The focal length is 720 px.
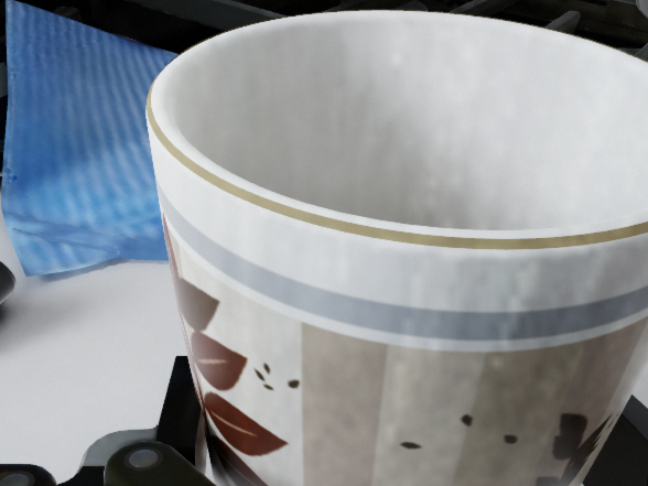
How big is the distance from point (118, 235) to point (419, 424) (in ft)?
0.64

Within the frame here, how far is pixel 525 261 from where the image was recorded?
0.08 m

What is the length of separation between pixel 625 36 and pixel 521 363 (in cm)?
58.2

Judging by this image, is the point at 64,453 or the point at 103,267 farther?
the point at 103,267

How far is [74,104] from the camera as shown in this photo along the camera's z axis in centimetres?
29.9

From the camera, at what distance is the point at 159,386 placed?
21.2cm

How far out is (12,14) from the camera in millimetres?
287

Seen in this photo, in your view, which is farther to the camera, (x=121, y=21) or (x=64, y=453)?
(x=121, y=21)

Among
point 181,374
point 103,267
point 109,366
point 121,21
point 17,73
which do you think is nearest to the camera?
point 181,374

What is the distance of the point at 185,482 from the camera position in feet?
0.34

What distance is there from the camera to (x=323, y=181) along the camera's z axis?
16.4 cm

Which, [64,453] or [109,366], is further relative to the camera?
[109,366]

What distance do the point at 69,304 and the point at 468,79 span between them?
15.4 cm

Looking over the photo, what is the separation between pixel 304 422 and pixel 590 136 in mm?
79

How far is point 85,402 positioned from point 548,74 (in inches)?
5.92

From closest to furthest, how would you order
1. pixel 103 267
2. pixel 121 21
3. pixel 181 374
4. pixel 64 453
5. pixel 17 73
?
pixel 181 374 < pixel 64 453 < pixel 103 267 < pixel 17 73 < pixel 121 21

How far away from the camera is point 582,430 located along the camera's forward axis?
0.11 meters

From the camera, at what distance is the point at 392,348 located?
0.09m

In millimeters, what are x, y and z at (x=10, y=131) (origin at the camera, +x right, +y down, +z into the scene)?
(-127, -45, 281)

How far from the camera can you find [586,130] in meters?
0.14

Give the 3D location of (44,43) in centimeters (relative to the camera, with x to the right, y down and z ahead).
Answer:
(-12.0, -8.6, 29.6)

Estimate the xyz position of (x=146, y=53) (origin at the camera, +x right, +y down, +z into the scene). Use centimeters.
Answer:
(-8.9, -9.4, 34.6)
